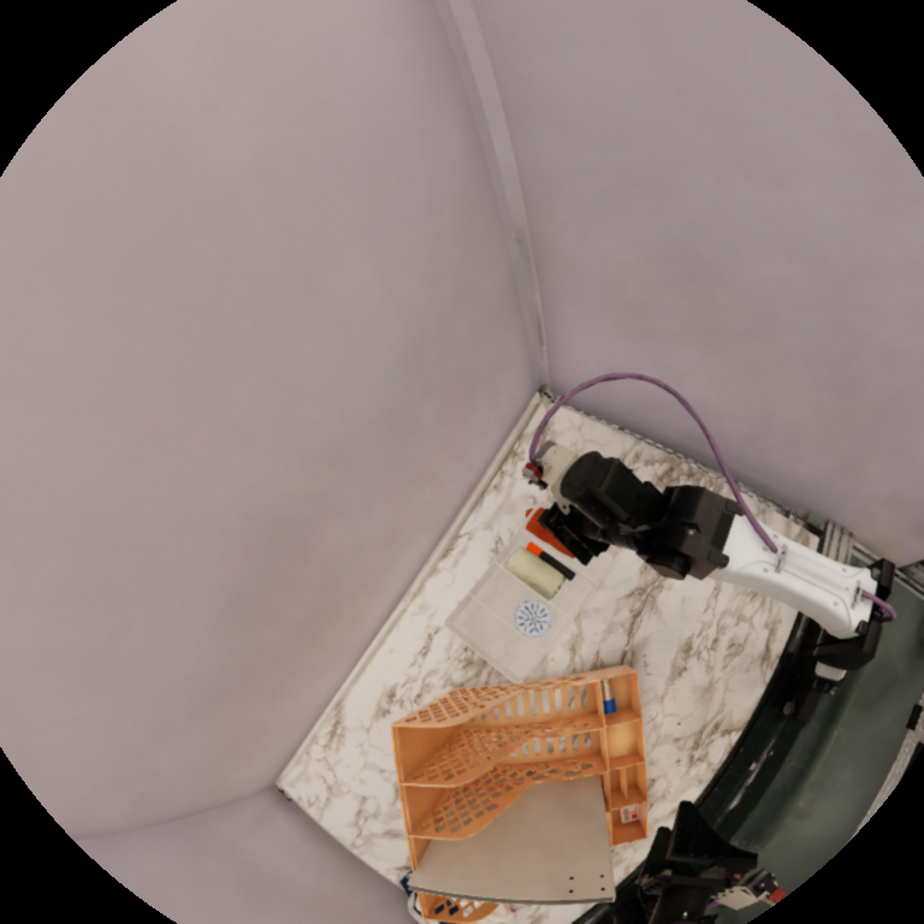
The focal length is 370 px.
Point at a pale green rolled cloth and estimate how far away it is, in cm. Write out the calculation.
Pixel: (528, 563)
Edge pixels: (510, 554), (558, 589)
Span in pixels = sqrt((558 - 510)^2 + (589 - 554)^2) = 59 px
Physical span ≈ 10.6 cm
Distance = focal length * physical span / span in pixels = 370 * 10.6 / 59 = 66.5 cm
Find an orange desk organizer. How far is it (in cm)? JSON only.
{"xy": [418, 742], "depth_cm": 40.2}
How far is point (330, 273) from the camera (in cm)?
28.0
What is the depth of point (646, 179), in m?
0.29
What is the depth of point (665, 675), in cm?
51.7
